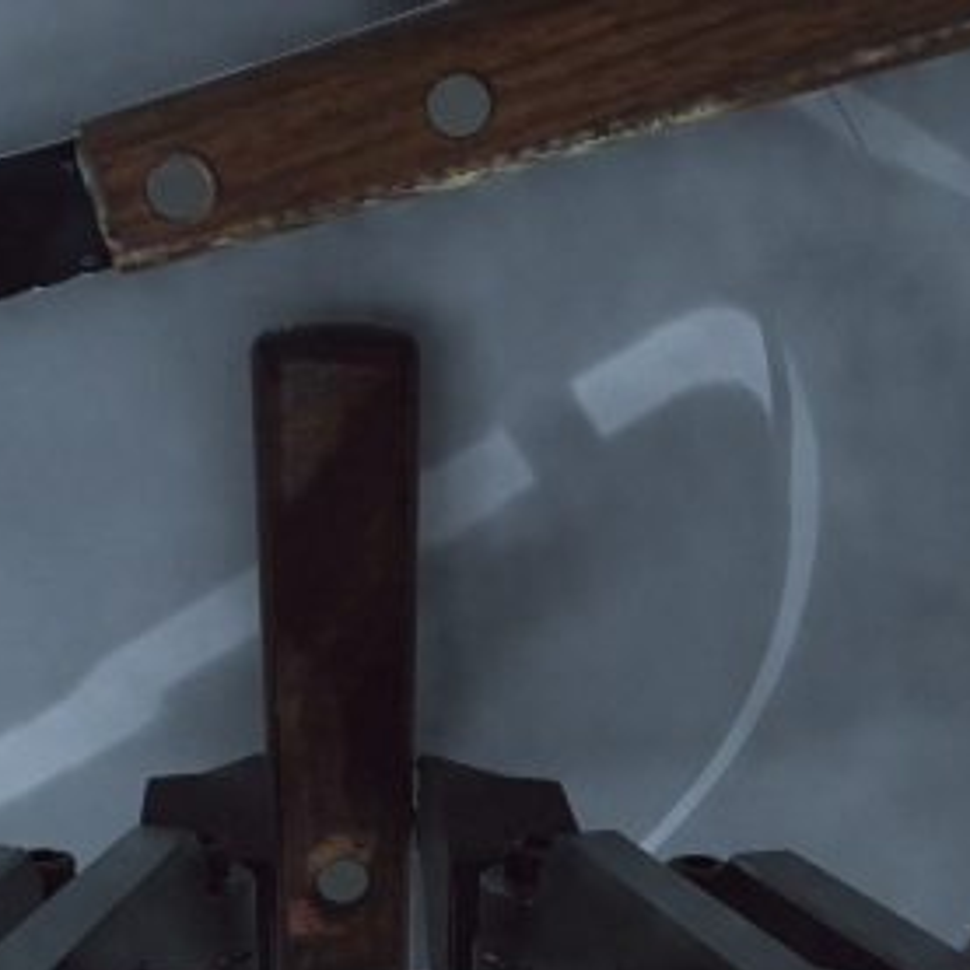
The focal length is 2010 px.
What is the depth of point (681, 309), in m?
0.214
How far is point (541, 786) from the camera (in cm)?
19.7
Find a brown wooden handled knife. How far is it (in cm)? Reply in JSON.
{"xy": [278, 138], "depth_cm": 18.4}
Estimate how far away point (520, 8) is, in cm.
18.0
